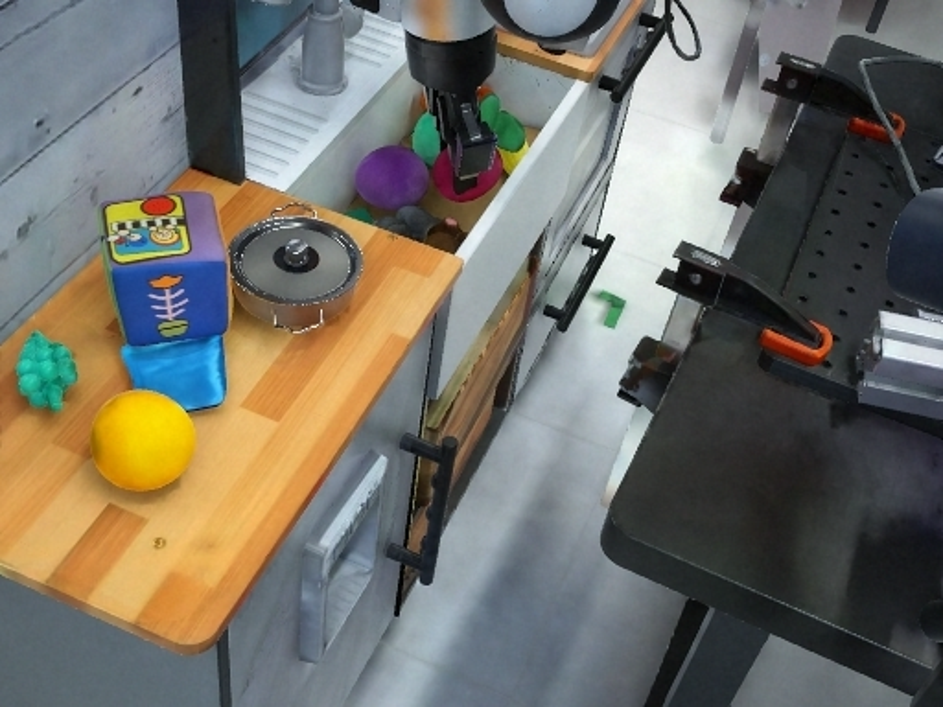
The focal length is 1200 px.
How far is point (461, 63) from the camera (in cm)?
96.5
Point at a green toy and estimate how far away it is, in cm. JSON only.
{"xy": [52, 376], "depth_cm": 78.1}
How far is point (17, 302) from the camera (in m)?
0.840
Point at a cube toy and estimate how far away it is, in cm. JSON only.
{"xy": [162, 336], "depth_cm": 83.9}
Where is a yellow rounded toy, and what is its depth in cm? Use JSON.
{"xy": [164, 446], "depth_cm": 73.5}
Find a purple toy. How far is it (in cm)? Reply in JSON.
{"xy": [378, 175], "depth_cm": 111.8}
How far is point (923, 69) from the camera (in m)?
1.001
